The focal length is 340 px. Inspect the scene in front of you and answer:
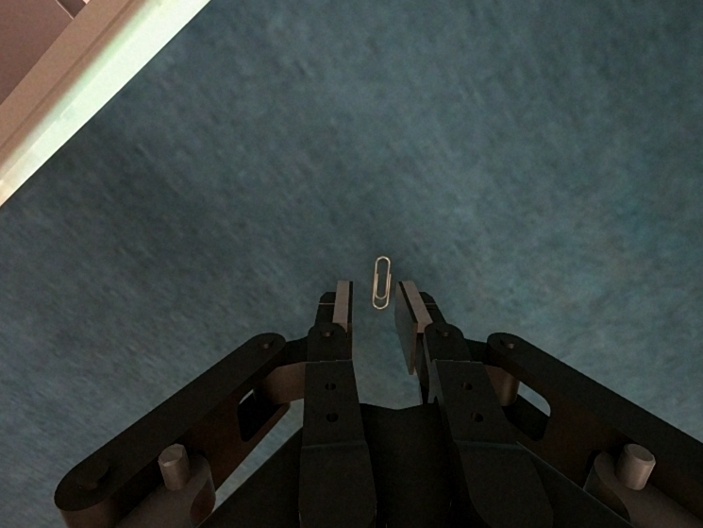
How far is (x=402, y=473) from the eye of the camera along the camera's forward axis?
6.4cm

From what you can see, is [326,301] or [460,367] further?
[326,301]

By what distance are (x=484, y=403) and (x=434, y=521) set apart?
26 millimetres

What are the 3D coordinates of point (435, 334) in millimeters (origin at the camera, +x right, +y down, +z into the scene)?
(26, 22, 106)

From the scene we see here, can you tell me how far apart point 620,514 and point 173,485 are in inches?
3.50

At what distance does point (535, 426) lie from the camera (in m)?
0.10

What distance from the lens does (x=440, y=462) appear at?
67mm

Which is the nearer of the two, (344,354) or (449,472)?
(449,472)

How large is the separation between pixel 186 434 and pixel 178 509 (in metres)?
0.01

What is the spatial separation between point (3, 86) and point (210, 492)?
0.19 m

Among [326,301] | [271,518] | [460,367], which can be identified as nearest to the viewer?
[271,518]

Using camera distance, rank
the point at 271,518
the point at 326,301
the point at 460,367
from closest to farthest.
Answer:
the point at 271,518 → the point at 460,367 → the point at 326,301

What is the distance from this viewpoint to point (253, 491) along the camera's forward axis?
61 millimetres

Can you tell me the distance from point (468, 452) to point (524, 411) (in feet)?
0.18

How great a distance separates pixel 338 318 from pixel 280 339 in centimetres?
2.2

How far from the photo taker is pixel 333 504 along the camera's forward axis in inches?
2.00

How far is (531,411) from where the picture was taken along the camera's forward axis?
10.3 centimetres

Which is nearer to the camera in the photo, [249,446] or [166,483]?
[166,483]

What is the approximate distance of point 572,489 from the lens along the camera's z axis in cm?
6.2

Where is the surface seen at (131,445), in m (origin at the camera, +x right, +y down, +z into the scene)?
(-0.045, 0.037, 0.069)

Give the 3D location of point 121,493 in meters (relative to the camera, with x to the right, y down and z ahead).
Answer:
(-0.042, 0.042, 0.061)

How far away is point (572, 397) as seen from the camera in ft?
0.27

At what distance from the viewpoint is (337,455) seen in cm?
5.8
